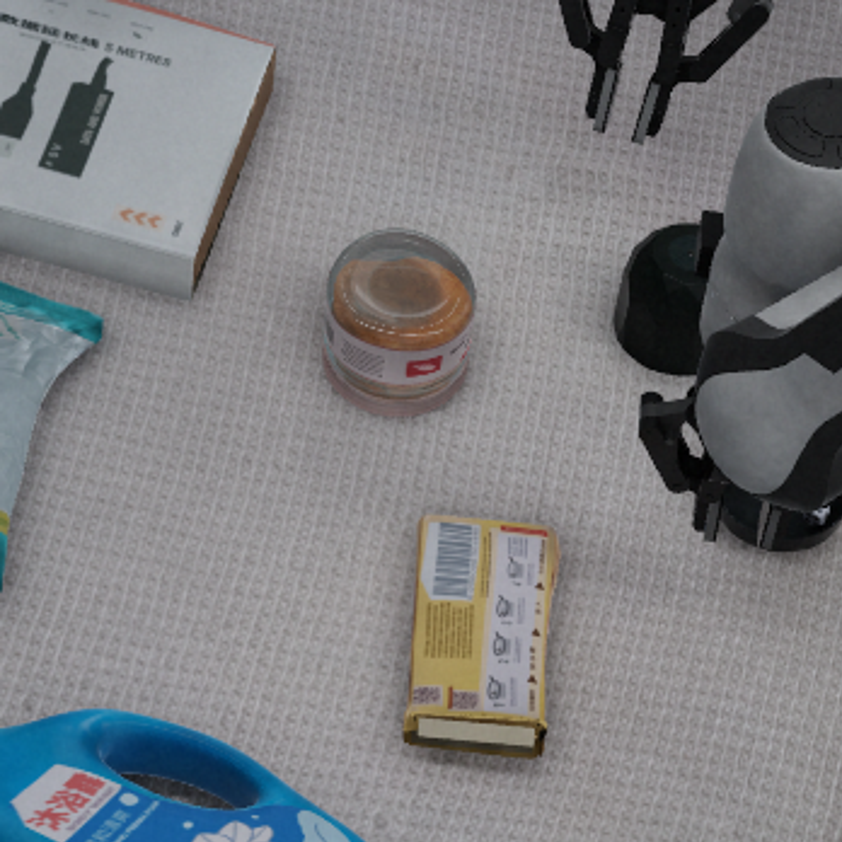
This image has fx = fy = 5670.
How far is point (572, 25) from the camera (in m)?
3.17
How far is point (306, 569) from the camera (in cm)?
312.4
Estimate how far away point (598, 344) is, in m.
3.25
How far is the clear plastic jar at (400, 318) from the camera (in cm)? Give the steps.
Real span ≈ 9.7 cm
Opposite edges: (400, 227), (400, 399)
Span in the image = 399 - 227 = 172 px
Depth = focal length * real span / span in the image = 5670 * 9.7 / 172 = 319.8 cm
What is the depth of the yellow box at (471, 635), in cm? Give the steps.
Real span ≈ 7.4 cm
Opposite edges: (411, 631), (546, 642)
Span in the image = sqrt((546 - 411)^2 + (642 - 631)^2) = 135 px
Depth = focal length * real span / span in the image = 5670 * 7.4 / 135 = 310.8 cm
